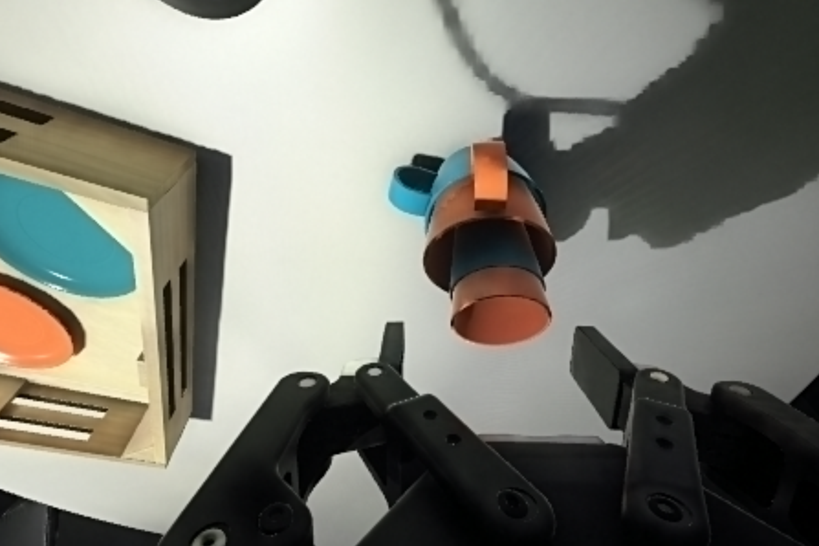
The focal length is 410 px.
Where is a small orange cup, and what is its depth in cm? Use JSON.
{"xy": [497, 292], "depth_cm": 15.3}
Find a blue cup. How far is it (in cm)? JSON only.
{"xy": [424, 196], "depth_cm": 18.9}
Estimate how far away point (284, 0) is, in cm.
17.4
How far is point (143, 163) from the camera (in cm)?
19.4
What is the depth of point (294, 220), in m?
0.246
